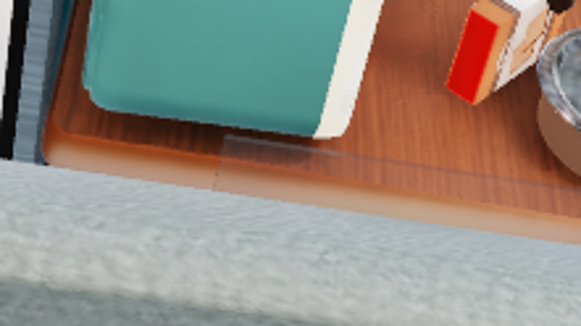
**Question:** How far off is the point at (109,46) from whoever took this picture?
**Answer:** approx. 0.629 m

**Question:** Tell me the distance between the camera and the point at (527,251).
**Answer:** approx. 0.539 m

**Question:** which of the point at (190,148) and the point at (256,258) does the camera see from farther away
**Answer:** the point at (190,148)

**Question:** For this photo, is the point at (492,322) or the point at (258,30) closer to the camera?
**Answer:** the point at (492,322)

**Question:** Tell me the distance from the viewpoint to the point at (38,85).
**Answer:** approx. 0.657 m

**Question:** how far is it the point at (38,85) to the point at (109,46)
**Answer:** approx. 0.045 m

